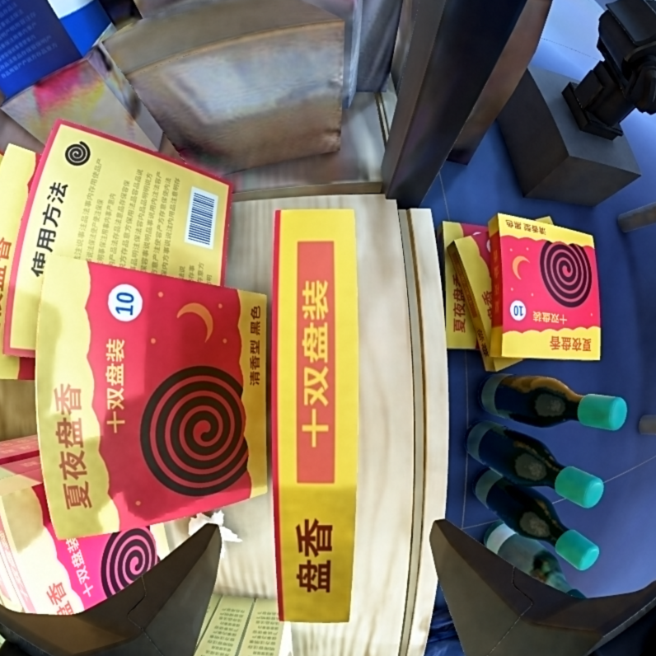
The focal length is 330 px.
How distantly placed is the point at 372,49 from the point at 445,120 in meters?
0.124

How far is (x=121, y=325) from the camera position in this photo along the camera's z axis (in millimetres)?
132

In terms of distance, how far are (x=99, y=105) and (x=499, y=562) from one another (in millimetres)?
325

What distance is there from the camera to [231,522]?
208 millimetres

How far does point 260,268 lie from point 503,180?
0.328m

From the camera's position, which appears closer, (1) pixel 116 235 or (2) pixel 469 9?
(2) pixel 469 9

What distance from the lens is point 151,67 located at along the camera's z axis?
111 mm

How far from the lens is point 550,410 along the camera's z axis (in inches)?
7.96

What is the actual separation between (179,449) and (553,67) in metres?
0.776

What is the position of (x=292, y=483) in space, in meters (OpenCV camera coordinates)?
(-0.009, 0.042, 0.082)

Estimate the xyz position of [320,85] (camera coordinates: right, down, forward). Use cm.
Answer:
(-0.3, -14.3, 15.8)

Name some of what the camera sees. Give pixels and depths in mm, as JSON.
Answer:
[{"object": "red yellow coil box", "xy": [302, 283], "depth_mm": 87}]

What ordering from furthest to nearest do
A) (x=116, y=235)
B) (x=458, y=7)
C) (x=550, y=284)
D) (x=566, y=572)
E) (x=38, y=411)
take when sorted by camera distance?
(x=566, y=572), (x=550, y=284), (x=116, y=235), (x=38, y=411), (x=458, y=7)

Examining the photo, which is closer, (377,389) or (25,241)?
(25,241)

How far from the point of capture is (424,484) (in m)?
0.213

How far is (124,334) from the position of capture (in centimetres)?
13.3

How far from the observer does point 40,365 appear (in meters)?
0.100

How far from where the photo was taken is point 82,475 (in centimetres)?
10.8
